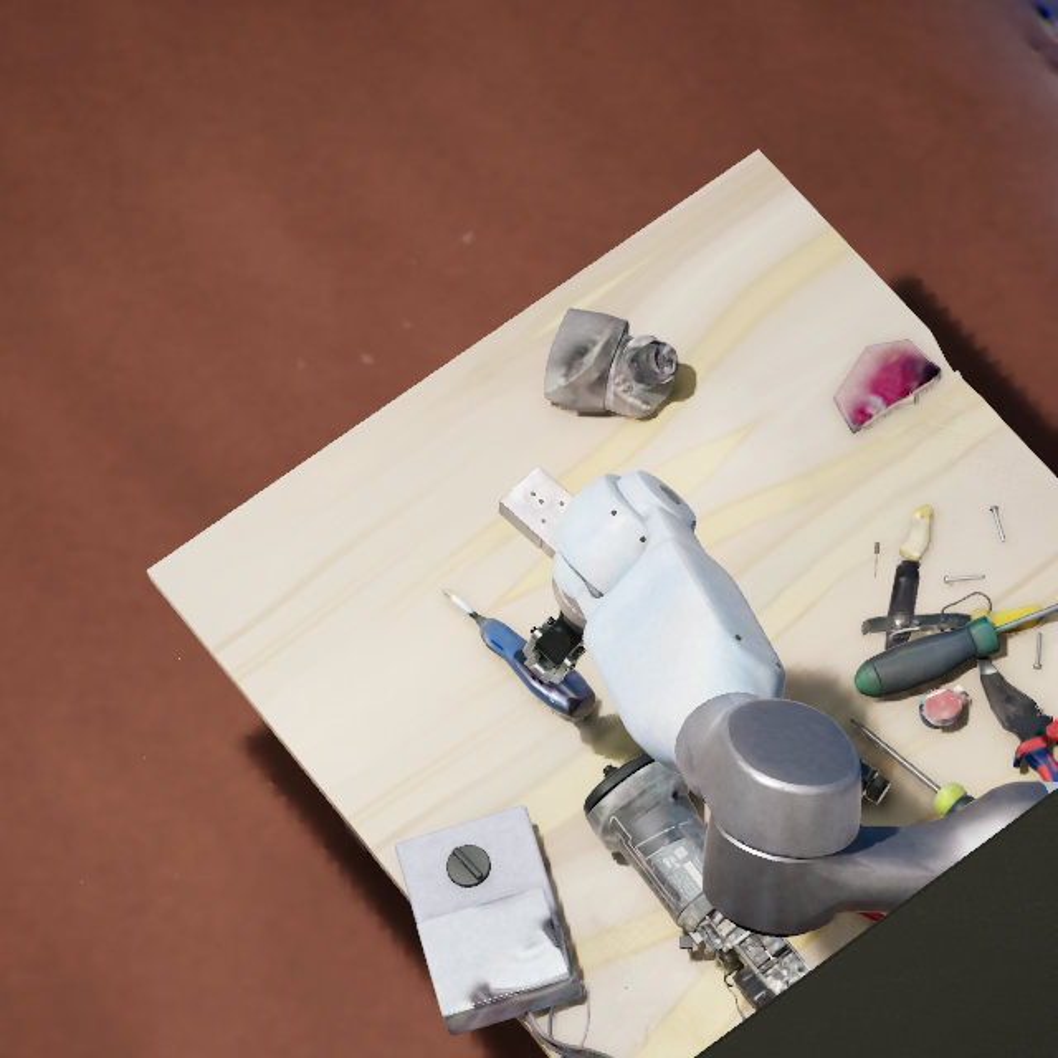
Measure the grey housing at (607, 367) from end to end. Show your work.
Physical size: about 10.7 cm
Edge pixels: (550, 348), (671, 388)
Size in the image = sqrt((671 - 550)^2 + (388 - 348)^2) = 127 px
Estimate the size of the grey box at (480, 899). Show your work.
Physical size: about 15.5 cm
Edge pixels: (457, 823), (516, 1016)
Size in the image = sqrt((516 - 457)^2 + (1016 - 823)^2) = 202 px
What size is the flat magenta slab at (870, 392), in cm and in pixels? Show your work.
Physical size: about 8.7 cm
Edge pixels: (844, 419), (917, 347)
Size in the image = sqrt((917 - 844)^2 + (419 - 347)^2) = 103 px
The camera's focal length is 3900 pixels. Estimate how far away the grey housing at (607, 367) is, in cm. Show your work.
Depth = focal length * physical size / size in the image = 3900 * 10.7 / 127 = 328.6 cm
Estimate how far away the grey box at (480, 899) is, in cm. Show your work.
Depth = focal length * physical size / size in the image = 3900 * 15.5 / 202 = 299.3 cm
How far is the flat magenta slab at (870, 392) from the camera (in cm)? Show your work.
Depth = focal length * physical size / size in the image = 3900 * 8.7 / 103 = 329.4 cm
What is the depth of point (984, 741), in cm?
299.9
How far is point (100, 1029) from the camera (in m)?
3.51
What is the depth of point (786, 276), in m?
3.21
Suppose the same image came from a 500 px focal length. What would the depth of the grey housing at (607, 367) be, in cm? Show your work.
Depth = focal length * physical size / size in the image = 500 * 10.7 / 127 = 42.1 cm
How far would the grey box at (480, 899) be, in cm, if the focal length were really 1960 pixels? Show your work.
Depth = focal length * physical size / size in the image = 1960 * 15.5 / 202 = 150.4 cm
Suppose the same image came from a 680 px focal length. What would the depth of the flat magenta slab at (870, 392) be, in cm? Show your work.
Depth = focal length * physical size / size in the image = 680 * 8.7 / 103 = 57.4 cm
